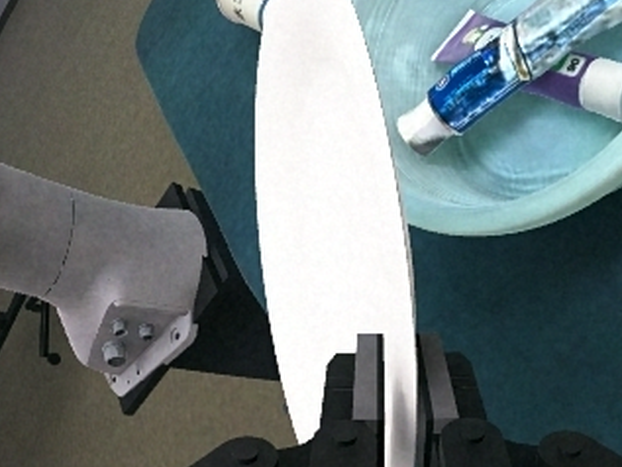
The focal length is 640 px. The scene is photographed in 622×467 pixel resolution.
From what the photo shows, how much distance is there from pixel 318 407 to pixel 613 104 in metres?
0.23

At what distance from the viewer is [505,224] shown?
29.9 centimetres

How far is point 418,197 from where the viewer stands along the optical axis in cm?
35.3

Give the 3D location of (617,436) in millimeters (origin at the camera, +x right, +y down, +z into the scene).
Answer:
(169, 120, 323)

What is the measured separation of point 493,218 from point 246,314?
402 mm

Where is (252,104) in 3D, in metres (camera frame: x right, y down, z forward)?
(-0.061, -0.131, 0.651)

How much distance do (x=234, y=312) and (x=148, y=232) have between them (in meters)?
0.12

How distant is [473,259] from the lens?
421mm

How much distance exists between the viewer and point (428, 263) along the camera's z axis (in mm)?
447

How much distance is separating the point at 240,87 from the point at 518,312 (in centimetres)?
41.0

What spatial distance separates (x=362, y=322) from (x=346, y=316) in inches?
0.78

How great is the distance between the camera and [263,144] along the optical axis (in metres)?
0.30

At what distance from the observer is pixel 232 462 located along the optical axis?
0.11 metres

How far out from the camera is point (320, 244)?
10.43 inches

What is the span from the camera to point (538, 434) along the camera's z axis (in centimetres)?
35.9

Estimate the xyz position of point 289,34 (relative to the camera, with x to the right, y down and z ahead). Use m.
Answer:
(-0.009, -0.074, 0.232)

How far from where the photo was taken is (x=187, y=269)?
0.62 m
